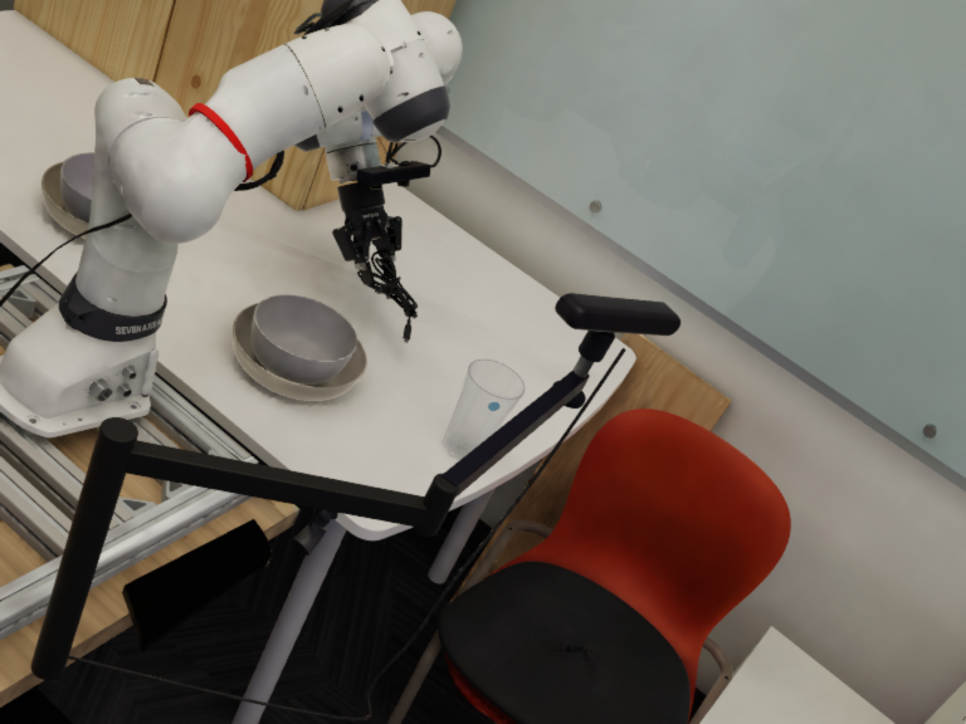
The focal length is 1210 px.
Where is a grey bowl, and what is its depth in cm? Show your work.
Position in the image: (279, 331)
Endpoints: (252, 320), (349, 359)
Size in pixels = sqrt((349 - 252)^2 + (359 - 320)^2) = 105 px
Real size ≈ 15.8 cm
Distance from the camera = focal length * real size / size in pixels = 1210 * 15.8 / 105 = 182.1 cm
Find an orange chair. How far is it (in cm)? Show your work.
Position in the image: (596, 607)
Endpoints: (497, 538), (716, 700)
Size in pixels = sqrt((716 - 497)^2 + (700 - 538)^2) = 272 px
Real size ≈ 49.6 cm
Distance from the camera = focal length * real size / size in pixels = 1210 * 49.6 / 272 = 220.6 cm
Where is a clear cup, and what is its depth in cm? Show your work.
Position in the image: (493, 378)
Endpoints: (456, 402), (504, 419)
Size in pixels = sqrt((504 - 456)^2 + (419 - 402)^2) = 51 px
Real size ≈ 7.8 cm
Distance from the camera = focal length * real size / size in pixels = 1210 * 7.8 / 51 = 185.1 cm
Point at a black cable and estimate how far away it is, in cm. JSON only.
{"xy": [390, 288], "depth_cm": 201.8}
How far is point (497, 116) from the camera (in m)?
2.449
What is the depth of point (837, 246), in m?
2.178
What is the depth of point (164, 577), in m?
1.419
